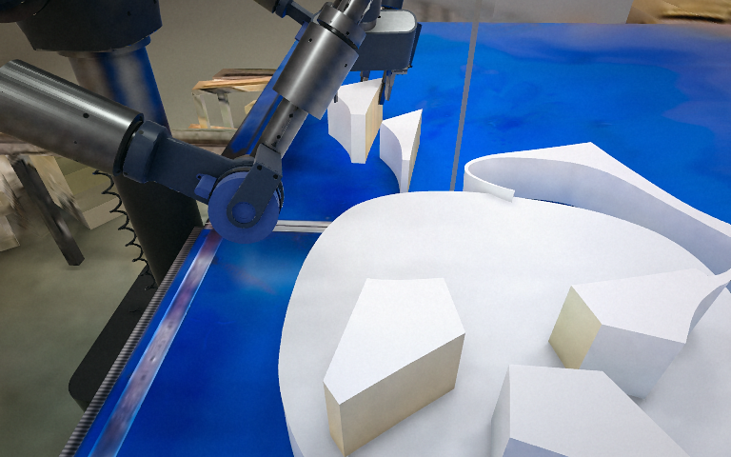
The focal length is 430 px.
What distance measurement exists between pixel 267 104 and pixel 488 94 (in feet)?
2.82

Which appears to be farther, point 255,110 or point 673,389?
point 255,110

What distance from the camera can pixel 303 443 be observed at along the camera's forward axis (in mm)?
491

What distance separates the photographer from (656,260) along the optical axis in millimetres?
723

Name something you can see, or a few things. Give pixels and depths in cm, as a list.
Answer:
- flat metal strip (186, 290): 82.8 cm
- white tapered block (398, 149): 109.5 cm
- thin grey strip (473, 44): 72.6 cm

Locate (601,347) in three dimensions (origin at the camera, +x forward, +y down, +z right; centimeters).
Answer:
(49.9, 13.6, 27.1)

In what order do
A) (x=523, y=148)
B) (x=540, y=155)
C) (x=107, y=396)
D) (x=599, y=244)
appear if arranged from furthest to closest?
(x=523, y=148)
(x=540, y=155)
(x=599, y=244)
(x=107, y=396)

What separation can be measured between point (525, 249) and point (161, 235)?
819mm

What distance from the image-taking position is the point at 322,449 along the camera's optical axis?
48.5 cm

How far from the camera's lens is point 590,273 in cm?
69.9

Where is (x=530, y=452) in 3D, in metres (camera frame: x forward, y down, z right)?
(0.383, 0.198, 0.146)

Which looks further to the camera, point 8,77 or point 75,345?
point 75,345

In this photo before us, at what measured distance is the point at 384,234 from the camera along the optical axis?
78.4 centimetres

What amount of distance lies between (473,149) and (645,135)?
556mm

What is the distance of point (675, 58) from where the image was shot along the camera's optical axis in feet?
6.38

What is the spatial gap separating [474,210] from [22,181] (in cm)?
193.1

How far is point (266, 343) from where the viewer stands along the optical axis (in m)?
0.73

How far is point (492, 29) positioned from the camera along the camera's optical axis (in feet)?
7.75
